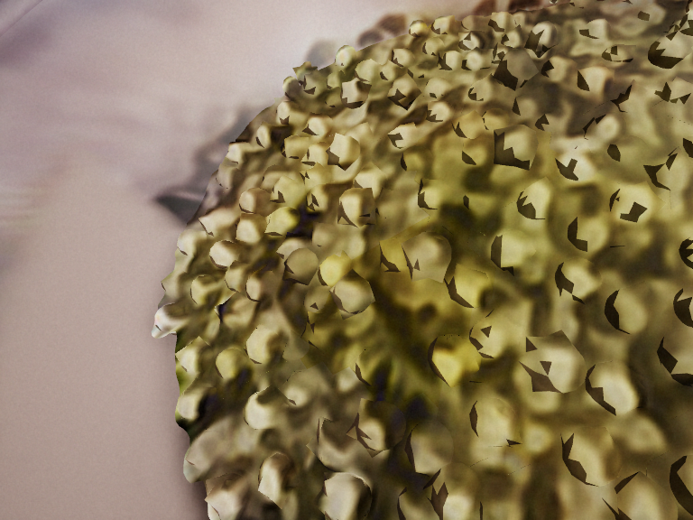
estimated depth of the spot at pixel (551, 519):
10.7 centimetres
greater camera distance (the spot at pixel (117, 386), the spot at pixel (343, 109)):
the spot at pixel (343, 109)
the spot at pixel (423, 328) camera range:
13.6 centimetres
distance from the spot at pixel (551, 519) to the spot at pixel (117, 386):
14.3 centimetres
range to the spot at pixel (494, 431):
11.3 centimetres
Euclidean the spot at pixel (343, 109)–the spot at pixel (423, 328):
13.4 centimetres
greater camera distance (the spot at pixel (248, 108), the spot at pixel (325, 311)):
the spot at pixel (248, 108)
